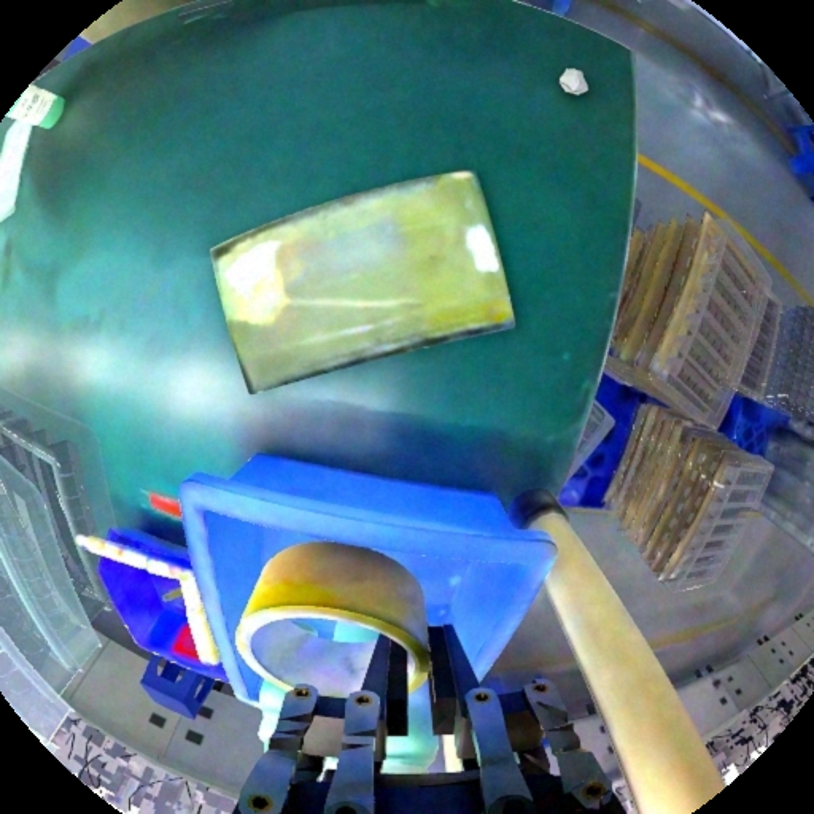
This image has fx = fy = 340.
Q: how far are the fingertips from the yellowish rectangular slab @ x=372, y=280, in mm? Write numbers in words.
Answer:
one hundred eighty-seven millimetres
